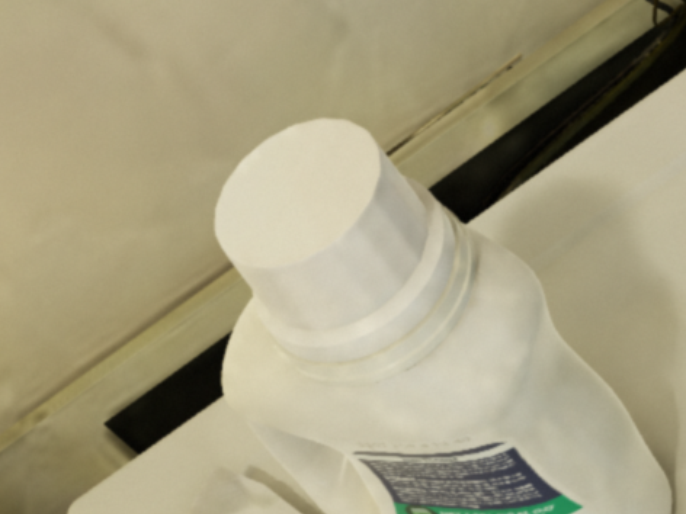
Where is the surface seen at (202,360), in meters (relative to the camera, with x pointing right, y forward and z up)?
(-0.083, 0.814, -0.062)

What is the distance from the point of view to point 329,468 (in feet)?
1.855

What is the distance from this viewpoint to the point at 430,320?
42.4cm

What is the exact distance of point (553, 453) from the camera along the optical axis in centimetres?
47.3

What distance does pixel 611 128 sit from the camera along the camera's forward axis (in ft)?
2.221

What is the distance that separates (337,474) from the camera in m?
0.565

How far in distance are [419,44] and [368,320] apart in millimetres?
365

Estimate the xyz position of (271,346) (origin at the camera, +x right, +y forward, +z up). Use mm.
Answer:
(-24, 466, -30)

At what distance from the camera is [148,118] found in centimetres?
71.8

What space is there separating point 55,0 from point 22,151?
0.083m

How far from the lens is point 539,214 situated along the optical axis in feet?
2.185

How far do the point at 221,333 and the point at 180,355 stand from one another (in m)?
0.027

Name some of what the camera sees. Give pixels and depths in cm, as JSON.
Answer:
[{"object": "small white laundry bottle", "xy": [510, 484], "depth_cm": 47.8}]

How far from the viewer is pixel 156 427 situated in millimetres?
831
